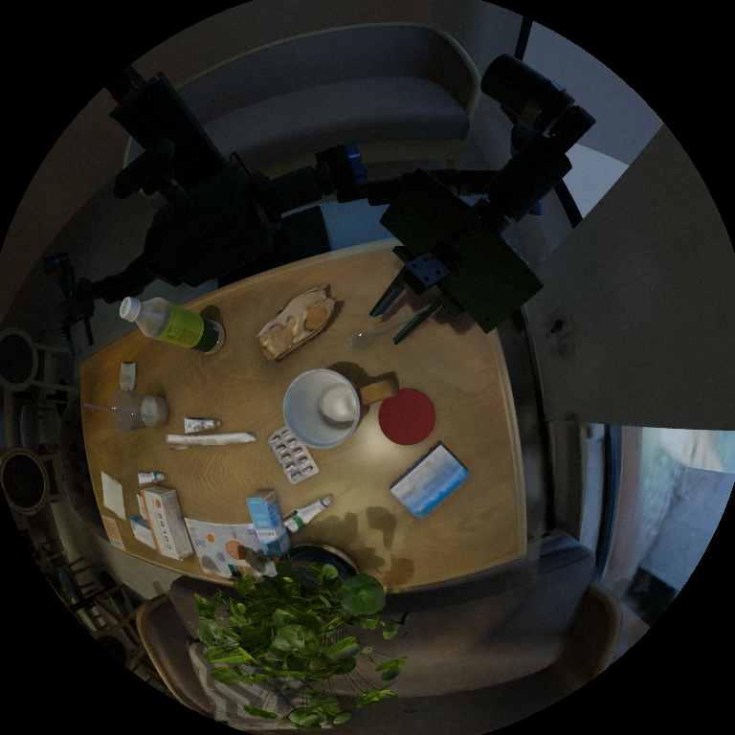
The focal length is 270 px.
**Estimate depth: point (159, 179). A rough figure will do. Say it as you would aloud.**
Thirty-one centimetres

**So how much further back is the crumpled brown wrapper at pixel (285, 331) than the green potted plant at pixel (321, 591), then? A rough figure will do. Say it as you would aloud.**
Sixteen centimetres

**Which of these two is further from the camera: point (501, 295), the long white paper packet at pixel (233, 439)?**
The long white paper packet at pixel (233, 439)

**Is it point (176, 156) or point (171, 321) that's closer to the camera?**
Point (171, 321)

